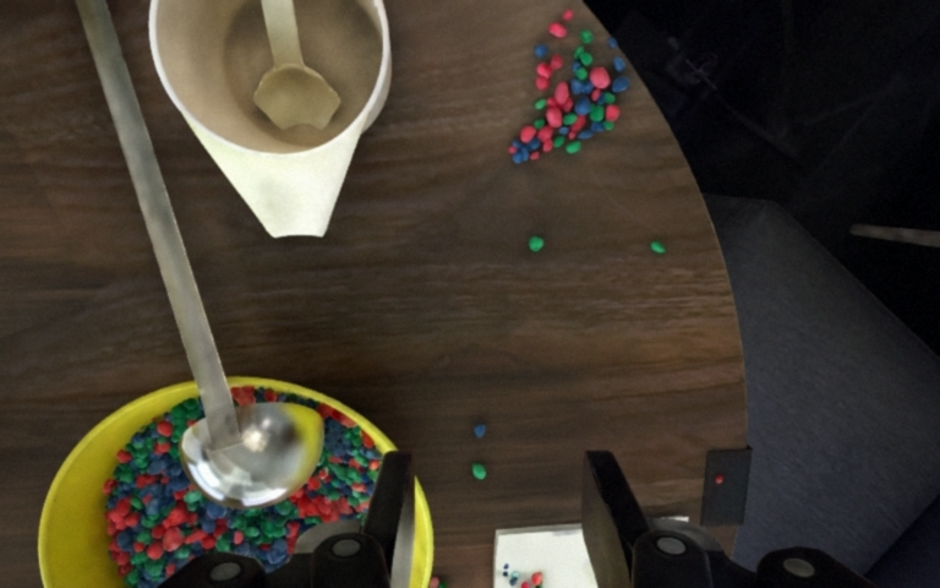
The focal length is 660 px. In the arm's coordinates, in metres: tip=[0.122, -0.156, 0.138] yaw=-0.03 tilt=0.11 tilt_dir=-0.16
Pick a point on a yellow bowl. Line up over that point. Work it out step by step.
Yellow bowl: at (80, 527)
Going straight down, the gripper lands at: (442, 287)
Gap right in the picture ≈ -0.175 m
Gap up in the picture ≈ -0.100 m
Picture right, in the arm's axes = (cos(yaw), sin(yaw)) = (cos(-0.03), sin(-0.03)) = (1.000, -0.030)
Picture up, in the arm's axes = (-sin(yaw), cos(yaw)) = (0.030, 1.000)
Move = gap right × picture right + gap up × picture up = -0.175 × (1.000, -0.030) + (-0.100) × (0.030, 1.000) = (-0.178, -0.095) m
Goal = tip + move = (0.122, -0.156) + (-0.178, -0.095) = (-0.056, -0.251) m
Length of the move = √((-0.178)² + (-0.095)²) = 0.202 m
Already lined up (within 0.02 m)? 0.202 ≥ 0.02, so no
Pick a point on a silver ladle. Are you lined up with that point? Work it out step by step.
Silver ladle: at (236, 444)
Going straight down, the gripper lands at: (442, 287)
Gap right in the picture ≈ -0.092 m
Gap up in the picture ≈ -0.046 m
Picture right, in the arm's axes = (cos(yaw), sin(yaw)) = (cos(-0.03), sin(-0.03)) = (1.000, -0.030)
Picture up, in the arm's axes = (-sin(yaw), cos(yaw)) = (0.030, 1.000)
Move = gap right × picture right + gap up × picture up = -0.092 × (1.000, -0.030) + (-0.046) × (0.030, 1.000) = (-0.093, -0.043) m
Goal = tip + move = (0.122, -0.156) + (-0.093, -0.043) = (0.029, -0.199) m
Length of the move = √((-0.093)² + (-0.043)²) = 0.102 m
Lined up (within 0.02 m)? 0.102 ≥ 0.02, so no
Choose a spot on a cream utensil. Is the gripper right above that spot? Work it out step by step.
Cream utensil: at (279, 92)
Going straight down, the gripper lands at: (442, 287)
Gap right in the picture ≈ -0.076 m
Gap up in the picture ≈ 0.099 m
Picture right, in the arm's axes = (cos(yaw), sin(yaw)) = (cos(-0.03), sin(-0.03)) = (1.000, -0.030)
Picture up, in the arm's axes = (-sin(yaw), cos(yaw)) = (0.030, 1.000)
Move = gap right × picture right + gap up × picture up = -0.076 × (1.000, -0.030) + 0.099 × (0.030, 1.000) = (-0.073, 0.101) m
Goal = tip + move = (0.122, -0.156) + (-0.073, 0.101) = (0.049, -0.055) m
Length of the move = √((-0.073)² + 0.101²) = 0.125 m
Lined up (within 0.02 m)? 0.125 ≥ 0.02, so no
